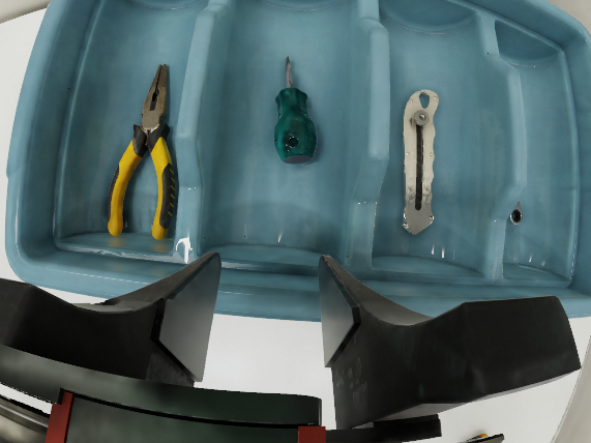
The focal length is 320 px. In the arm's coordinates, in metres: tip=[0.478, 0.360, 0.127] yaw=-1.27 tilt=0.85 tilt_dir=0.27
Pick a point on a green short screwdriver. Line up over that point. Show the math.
Green short screwdriver: at (300, 146)
Spot straight below the gripper: (271, 234)
Error right in the picture ≈ 0.020 m
Error up in the picture ≈ 0.068 m
Picture right, in the arm's axes = (cos(yaw), sin(yaw)) = (cos(-1.27), sin(-1.27)) = (0.296, -0.955)
Picture up, in the arm's axes = (-sin(yaw), cos(yaw)) = (0.955, 0.296)
Move = error right · picture right + error up · picture up = 0.020 · (0.296, -0.955) + 0.068 · (0.955, 0.296) = (0.071, 0.001) m
Goal = tip + move = (0.478, 0.360) + (0.071, 0.001) = (0.549, 0.361) m
Length of the move = √(0.071² + 0.001²) = 0.071 m
Lined up to begin with (within 0.02 m)? 0.071 ≥ 0.02, so no
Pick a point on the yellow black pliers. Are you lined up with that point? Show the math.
Yellow black pliers: at (156, 134)
Spot straight below the gripper: (271, 234)
Error right in the picture ≈ -0.098 m
Error up in the picture ≈ 0.084 m
Picture right, in the arm's axes = (cos(yaw), sin(yaw)) = (cos(-1.27), sin(-1.27)) = (0.296, -0.955)
Picture up, in the arm's axes = (-sin(yaw), cos(yaw)) = (0.955, 0.296)
Move = error right · picture right + error up · picture up = -0.098 · (0.296, -0.955) + 0.084 · (0.955, 0.296) = (0.051, 0.118) m
Goal = tip + move = (0.478, 0.360) + (0.051, 0.118) = (0.529, 0.478) m
Length of the move = √(0.051² + 0.118²) = 0.129 m
Lined up (within 0.02 m)? 0.129 ≥ 0.02, so no
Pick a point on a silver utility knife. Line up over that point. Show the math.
Silver utility knife: at (418, 126)
Spot straight below the gripper: (271, 234)
Error right in the picture ≈ 0.131 m
Error up in the picture ≈ 0.102 m
Picture right, in the arm's axes = (cos(yaw), sin(yaw)) = (cos(-1.27), sin(-1.27)) = (0.296, -0.955)
Picture up, in the arm's axes = (-sin(yaw), cos(yaw)) = (0.955, 0.296)
Move = error right · picture right + error up · picture up = 0.131 · (0.296, -0.955) + 0.102 · (0.955, 0.296) = (0.136, -0.095) m
Goal = tip + move = (0.478, 0.360) + (0.136, -0.095) = (0.614, 0.265) m
Length of the move = √(0.136² + (-0.095)²) = 0.166 m
Lined up to begin with (within 0.02 m)? 0.166 ≥ 0.02, so no
